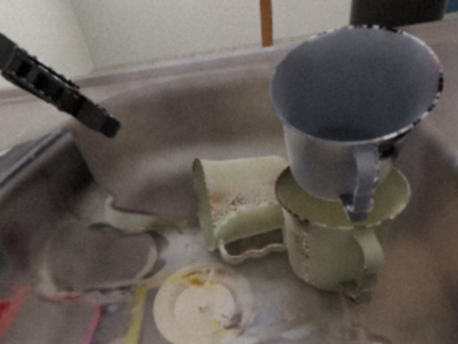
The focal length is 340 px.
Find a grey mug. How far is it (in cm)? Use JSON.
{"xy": [337, 113], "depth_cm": 26.1}
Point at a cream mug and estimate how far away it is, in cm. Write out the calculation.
Pixel: (230, 216)
Endpoints: (240, 159), (244, 260)
Size in the image = √((244 − 240)² + (260 − 159)²) = 101 px
Actual size ≈ 9.0 cm
Depth = focal length × actual size / size in the image = 340 × 9.0 / 101 = 30.3 cm
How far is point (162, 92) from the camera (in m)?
0.407
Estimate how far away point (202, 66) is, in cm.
40.8
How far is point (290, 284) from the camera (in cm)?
29.2
